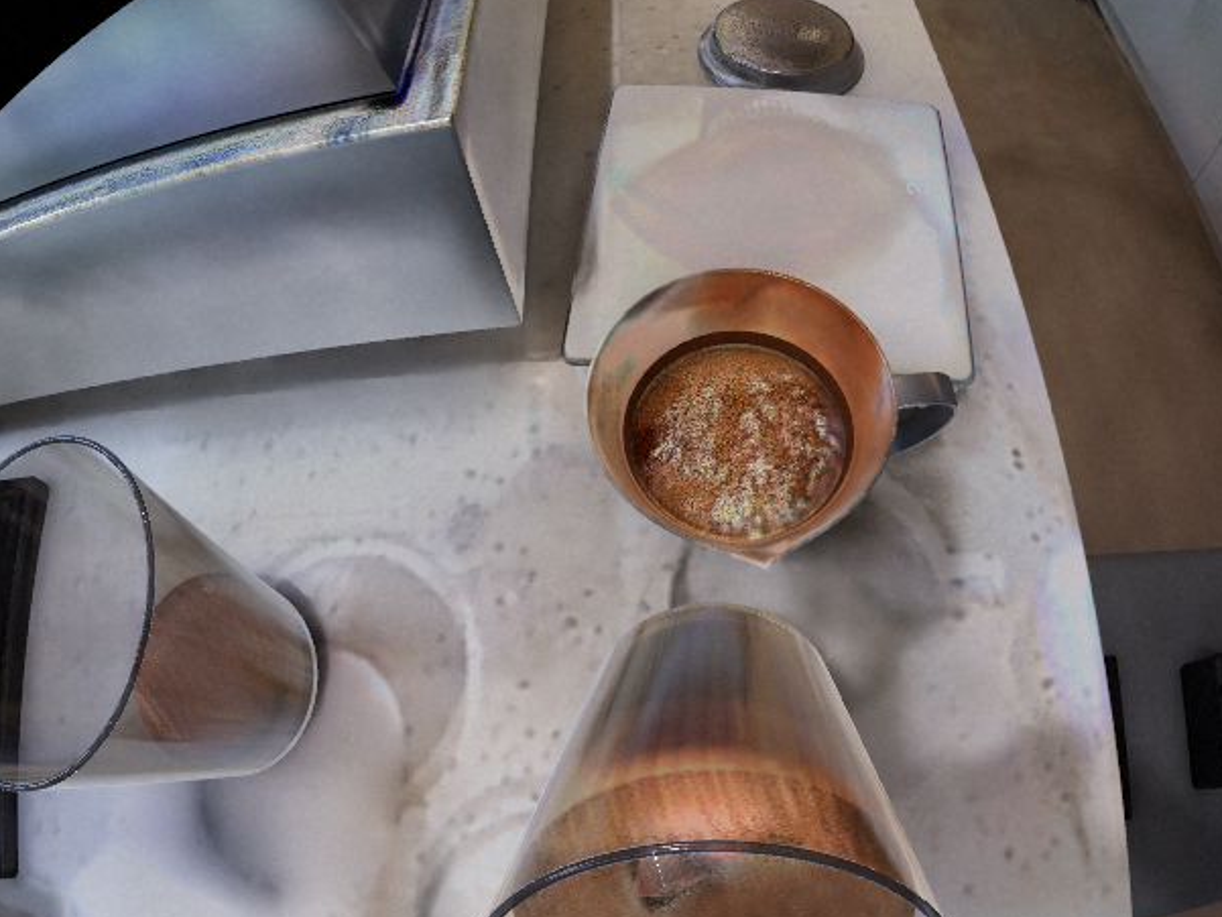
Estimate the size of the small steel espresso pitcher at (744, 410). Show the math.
Real span ≈ 7.4 cm
Edge pixels: (615, 321), (865, 494)
Span in pixels = √((865 − 615)² + (494 − 321)²) = 304 px
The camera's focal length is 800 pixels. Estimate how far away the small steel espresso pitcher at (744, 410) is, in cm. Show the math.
Depth = focal length × real span ÷ span in pixels = 800 × 7.4 ÷ 304 = 19.5 cm
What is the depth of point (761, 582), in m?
0.225
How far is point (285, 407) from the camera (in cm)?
24.4
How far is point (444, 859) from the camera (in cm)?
19.7
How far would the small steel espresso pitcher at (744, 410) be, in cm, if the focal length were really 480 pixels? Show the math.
Depth = focal length × real span ÷ span in pixels = 480 × 7.4 ÷ 304 = 11.7 cm
